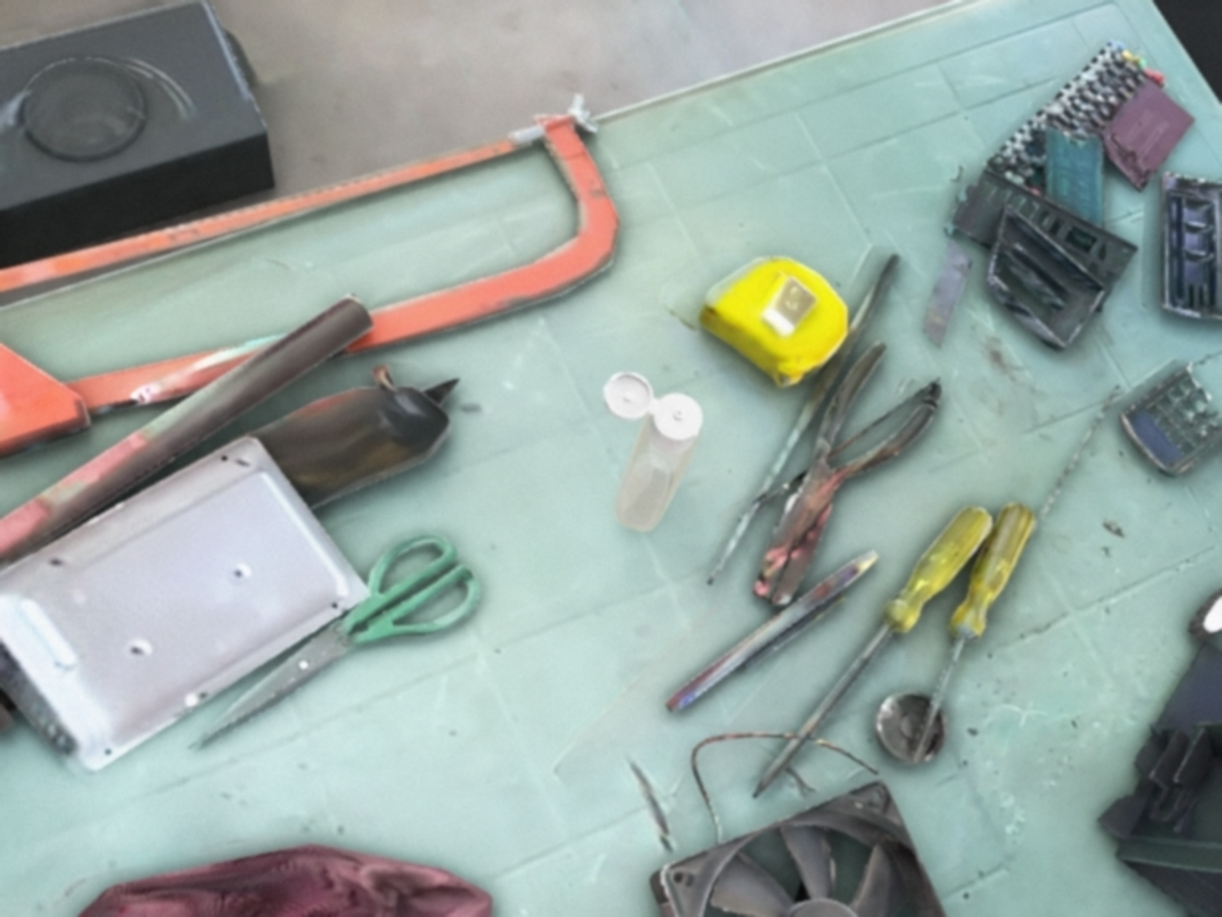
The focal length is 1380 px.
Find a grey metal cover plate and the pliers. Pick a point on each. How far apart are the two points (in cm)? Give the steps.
Grey metal cover plate: at (223, 580), depth: about 67.4 cm
Pliers: at (804, 542), depth: about 73.3 cm
Offset across the image: about 29.2 cm
Depth offset = 73.3 - 67.4 = 5.9 cm
Distance = sqrt(offset across the image^2 + depth offset^2) = sqrt(29.2^2 + 5.9^2) = 29.8 cm
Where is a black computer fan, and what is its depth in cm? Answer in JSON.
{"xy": [910, 879], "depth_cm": 66.6}
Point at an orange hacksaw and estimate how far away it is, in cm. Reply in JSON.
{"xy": [452, 306], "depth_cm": 75.7}
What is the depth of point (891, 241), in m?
0.81
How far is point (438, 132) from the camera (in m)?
1.65
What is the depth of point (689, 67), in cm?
173.7
